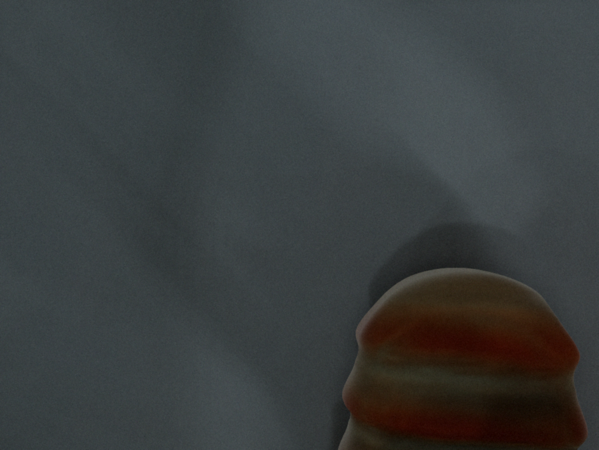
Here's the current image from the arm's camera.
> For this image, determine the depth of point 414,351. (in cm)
approx. 17.0 centimetres
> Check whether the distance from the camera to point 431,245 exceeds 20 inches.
nope
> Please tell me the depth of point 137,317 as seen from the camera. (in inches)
approx. 8.9 inches
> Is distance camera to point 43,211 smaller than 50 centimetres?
yep
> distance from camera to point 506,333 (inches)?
approx. 6.7 inches
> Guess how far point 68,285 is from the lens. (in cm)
approx. 22.6 centimetres
